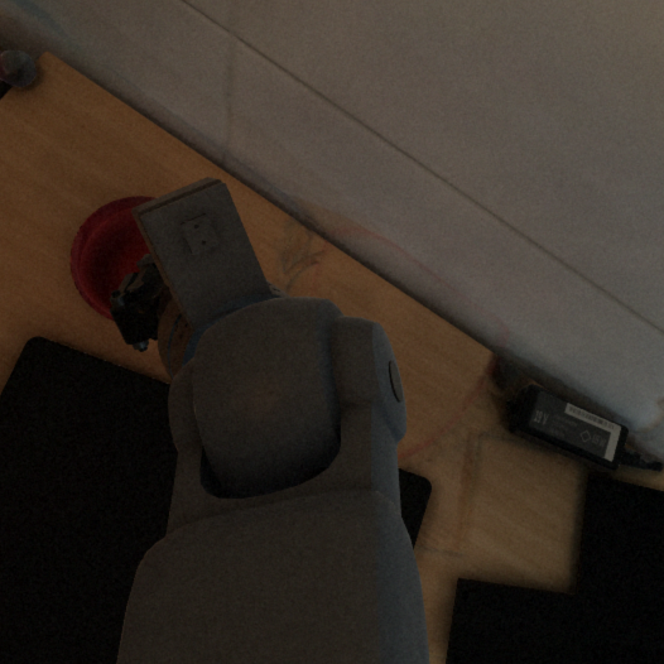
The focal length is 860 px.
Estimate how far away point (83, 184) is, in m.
0.71
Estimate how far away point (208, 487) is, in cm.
35.1
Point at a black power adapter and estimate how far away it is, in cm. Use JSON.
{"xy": [597, 448], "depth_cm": 75.4}
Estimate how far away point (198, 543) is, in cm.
30.5
